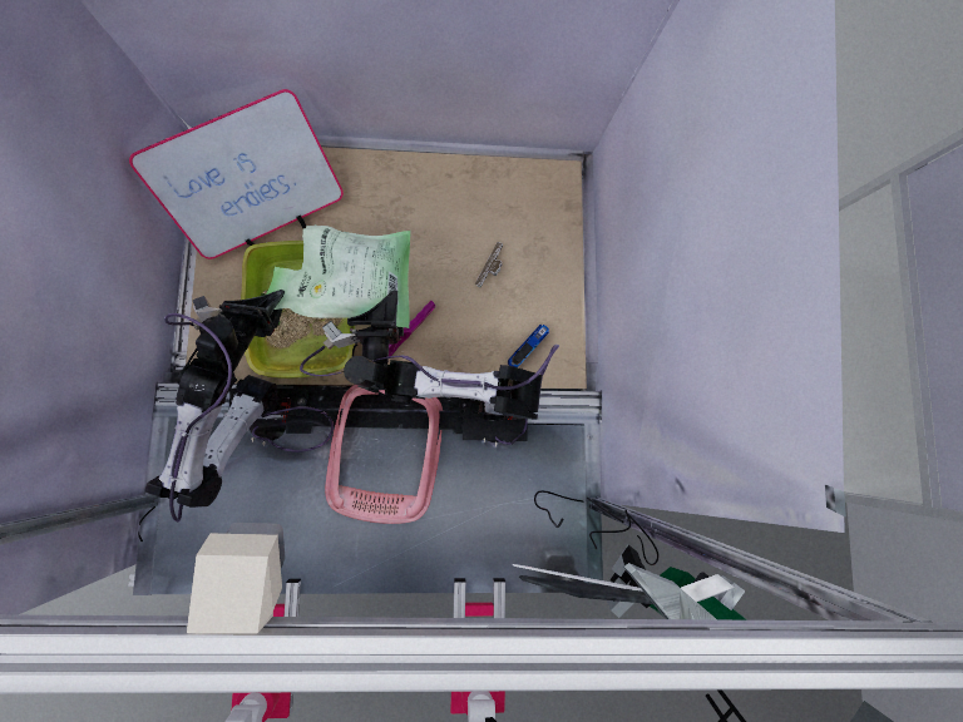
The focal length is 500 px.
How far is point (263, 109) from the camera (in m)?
1.220
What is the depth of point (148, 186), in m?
1.213
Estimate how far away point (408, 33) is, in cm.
110.0
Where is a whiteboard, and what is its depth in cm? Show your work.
Pixel: (218, 164)
Edge pixels: (165, 209), (318, 139)
Apparent size = √((318 − 165)² + (209 − 139)²) = 168 px
Actual size ≈ 42.0 cm
Distance = focal length × actual size ÷ apparent size = 500 × 42.0 ÷ 168 = 125.0 cm
